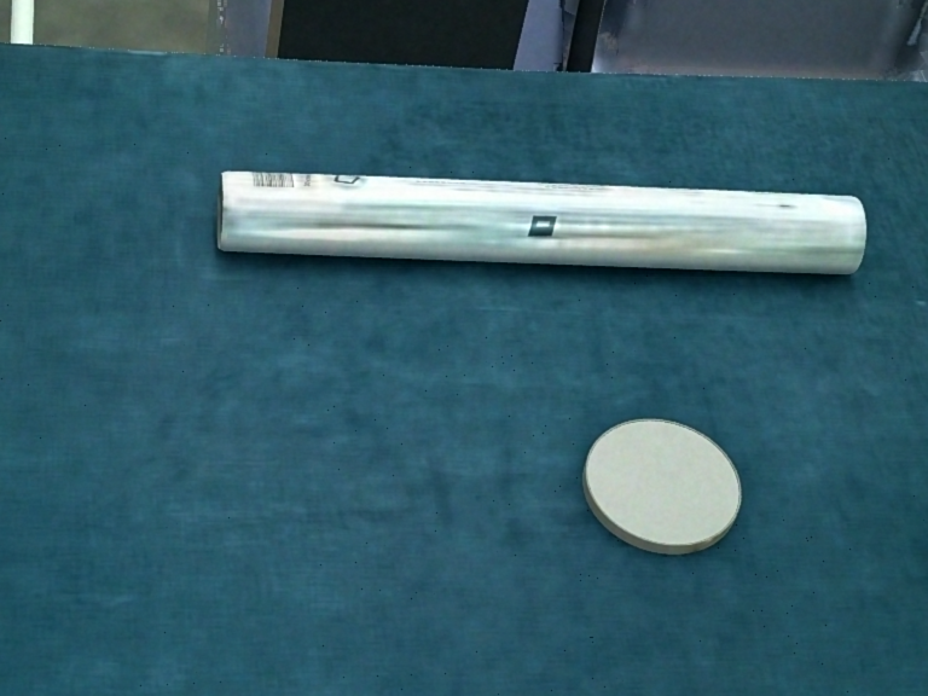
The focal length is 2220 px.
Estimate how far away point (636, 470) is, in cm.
97.2
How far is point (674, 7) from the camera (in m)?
1.346
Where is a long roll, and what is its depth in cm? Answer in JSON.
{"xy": [522, 207], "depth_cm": 102.7}
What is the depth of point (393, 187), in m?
1.020
